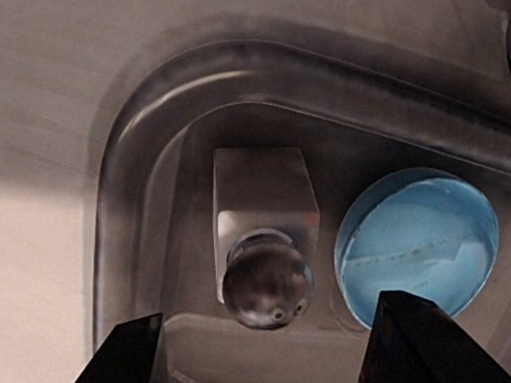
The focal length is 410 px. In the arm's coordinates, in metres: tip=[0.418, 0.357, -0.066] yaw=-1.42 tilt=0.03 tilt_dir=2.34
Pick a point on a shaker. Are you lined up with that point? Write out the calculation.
Shaker: at (256, 272)
Where the gripper would land: (262, 311)
Offset right in the image: about -0.002 m
Offset up in the image: about 0.009 m
Image right, in the arm's axes = (cos(yaw), sin(yaw)) = (cos(-1.42), sin(-1.42)) = (0.150, -0.989)
Image up, in the arm's axes = (-sin(yaw), cos(yaw)) = (0.989, 0.150)
Move = offset right * image right + offset up * image up = -0.002 * (0.150, -0.989) + 0.009 * (0.989, 0.150) = (0.009, 0.003) m
New position = tip + move = (0.418, 0.357) + (0.009, 0.003) = (0.427, 0.360) m
Distance to move = sqrt(0.009^2 + 0.003^2) = 0.009 m
Lined up (within 0.02 m)? 0.009 < 0.02, so yes
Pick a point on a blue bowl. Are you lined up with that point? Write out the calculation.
Blue bowl: at (449, 245)
Where the gripper would land: (262, 311)
Offset right in the image: about 0.104 m
Offset up in the image: about -0.022 m, ignoring height (the point only appears above the landing spot because of the viewpoint)
Image right, in the arm's axes = (cos(yaw), sin(yaw)) = (cos(-1.42), sin(-1.42)) = (0.150, -0.989)
Image up, in the arm's axes = (-sin(yaw), cos(yaw)) = (0.989, 0.150)
Move = offset right * image right + offset up * image up = 0.104 * (0.150, -0.989) + (-0.022) * (0.989, 0.150) = (-0.006, -0.106) m
New position = tip + move = (0.418, 0.357) + (-0.006, -0.106) = (0.412, 0.251) m
Distance to move = sqrt((-0.006)^2 + (-0.106)^2) = 0.106 m
Lined up (within 0.02 m)? 0.106 >= 0.02, so no
